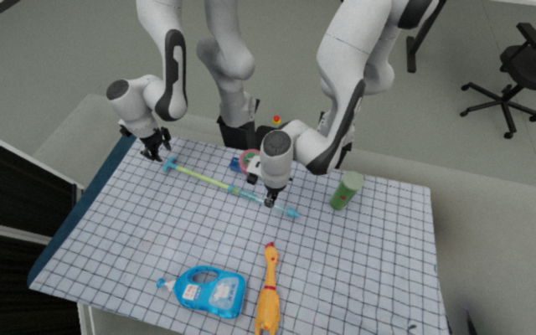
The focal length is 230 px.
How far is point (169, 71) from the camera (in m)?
0.644
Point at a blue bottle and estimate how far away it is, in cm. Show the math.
Pixel: (225, 287)
Opposite edges: (175, 280), (243, 299)
Apparent size = √((243 - 175)² + (299 - 280)²) = 71 px
True size ≈ 23.0 cm
Depth = focal length × true size / apparent size = 230 × 23.0 / 71 = 74.5 cm
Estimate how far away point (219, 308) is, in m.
0.721
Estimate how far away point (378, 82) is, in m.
0.783
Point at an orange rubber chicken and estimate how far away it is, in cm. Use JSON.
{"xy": [270, 297], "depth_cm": 74.4}
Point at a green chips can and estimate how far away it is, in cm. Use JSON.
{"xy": [340, 196], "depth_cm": 84.3}
